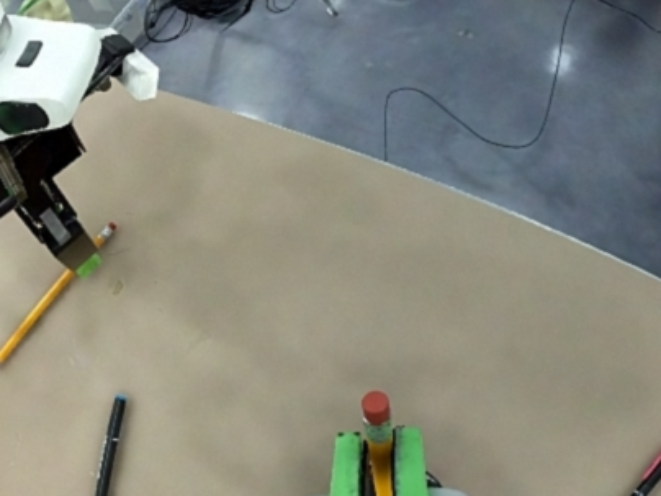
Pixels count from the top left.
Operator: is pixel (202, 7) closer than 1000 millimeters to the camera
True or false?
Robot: false
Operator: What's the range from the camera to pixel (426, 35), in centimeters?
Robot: about 160.2 centimeters
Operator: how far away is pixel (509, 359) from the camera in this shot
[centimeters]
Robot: about 33.5 centimeters
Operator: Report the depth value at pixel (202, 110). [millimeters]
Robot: about 451 millimeters
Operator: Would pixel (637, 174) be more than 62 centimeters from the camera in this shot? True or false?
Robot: true
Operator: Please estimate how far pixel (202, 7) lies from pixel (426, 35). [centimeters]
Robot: about 84.9 centimeters
